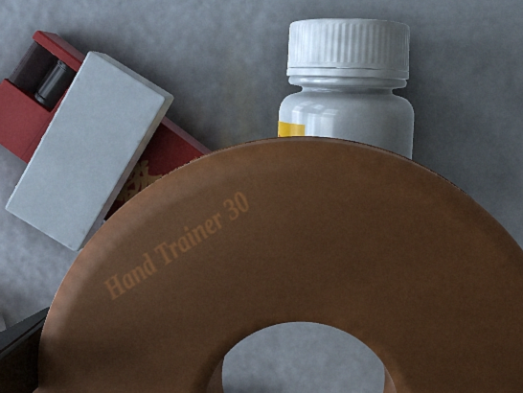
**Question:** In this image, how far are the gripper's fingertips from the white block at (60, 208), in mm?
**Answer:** approx. 87 mm

